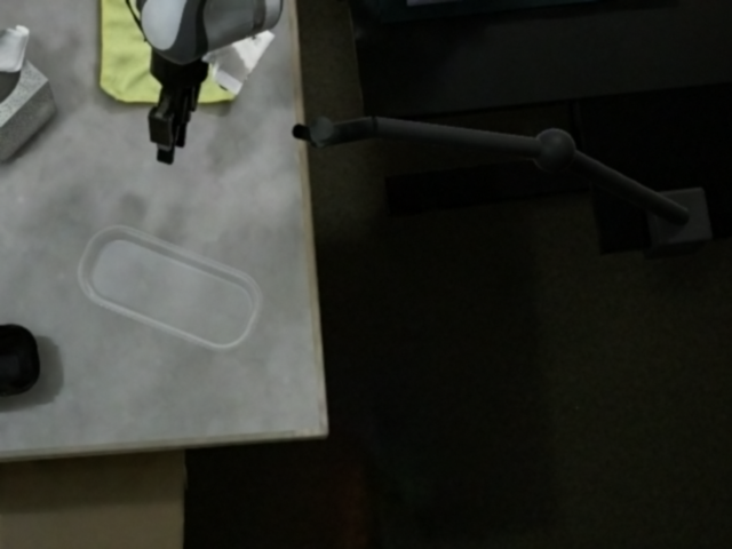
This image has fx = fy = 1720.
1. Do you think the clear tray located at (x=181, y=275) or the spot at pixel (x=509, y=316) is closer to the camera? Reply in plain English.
The clear tray located at (x=181, y=275) is closest.
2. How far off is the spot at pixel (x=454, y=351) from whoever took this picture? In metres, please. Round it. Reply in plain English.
3.1 m.
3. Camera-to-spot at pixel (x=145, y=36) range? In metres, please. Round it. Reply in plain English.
I'd say 2.0 m.
